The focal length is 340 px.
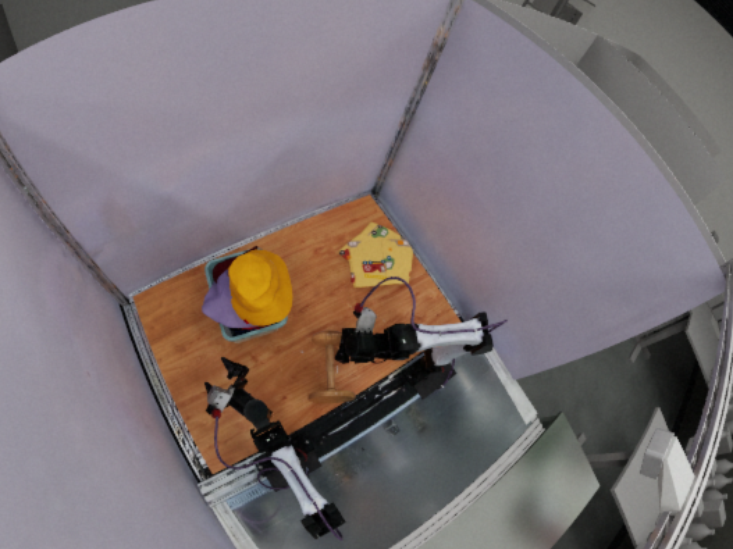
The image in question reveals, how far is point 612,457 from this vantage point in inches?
60.95

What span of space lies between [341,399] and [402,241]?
2.352 ft

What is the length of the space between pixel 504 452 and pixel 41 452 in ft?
4.694

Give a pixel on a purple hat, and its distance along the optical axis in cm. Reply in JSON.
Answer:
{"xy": [223, 296], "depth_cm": 98.2}

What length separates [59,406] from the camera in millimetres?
390

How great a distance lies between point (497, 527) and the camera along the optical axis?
105.4 cm

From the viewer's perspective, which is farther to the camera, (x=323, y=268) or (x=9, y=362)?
(x=323, y=268)

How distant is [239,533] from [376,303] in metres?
0.966

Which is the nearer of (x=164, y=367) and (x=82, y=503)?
(x=82, y=503)

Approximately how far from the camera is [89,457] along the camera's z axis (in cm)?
40.1

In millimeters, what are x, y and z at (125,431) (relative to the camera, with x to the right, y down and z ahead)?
(-570, 378, 620)

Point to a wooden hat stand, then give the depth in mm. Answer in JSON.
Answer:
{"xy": [326, 342], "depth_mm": 1105}

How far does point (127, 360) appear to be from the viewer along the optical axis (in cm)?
90.7

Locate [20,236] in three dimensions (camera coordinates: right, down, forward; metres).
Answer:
(-0.717, -0.083, 0.452)

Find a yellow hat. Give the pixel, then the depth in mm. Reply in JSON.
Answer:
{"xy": [262, 270], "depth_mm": 945}

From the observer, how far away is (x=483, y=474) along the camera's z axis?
111.3 centimetres

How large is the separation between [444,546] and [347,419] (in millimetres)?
651

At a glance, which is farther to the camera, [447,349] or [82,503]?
[447,349]

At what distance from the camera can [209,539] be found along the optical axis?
26.52 inches

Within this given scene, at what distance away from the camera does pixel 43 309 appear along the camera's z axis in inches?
18.76
